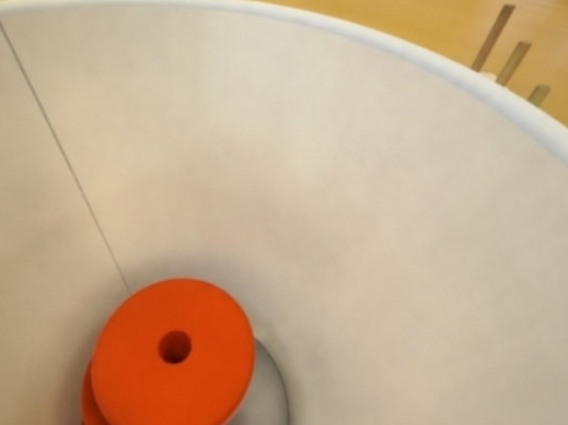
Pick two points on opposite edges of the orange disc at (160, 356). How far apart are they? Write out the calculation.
Physical size ≈ 3.6 cm
Endpoints: (102, 328), (244, 398)
Size in the image = √((244 − 102)² + (398 − 328)²) = 158 px
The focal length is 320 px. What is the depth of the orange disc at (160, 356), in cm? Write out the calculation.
Depth = focal length × physical size ÷ size in the image = 320 × 3.6 ÷ 158 = 7.3 cm
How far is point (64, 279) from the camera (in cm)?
7.7
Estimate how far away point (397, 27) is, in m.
0.368
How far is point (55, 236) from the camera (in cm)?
7.1
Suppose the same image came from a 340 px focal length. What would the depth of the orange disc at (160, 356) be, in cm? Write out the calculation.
Depth = focal length × physical size ÷ size in the image = 340 × 3.6 ÷ 158 = 7.7 cm
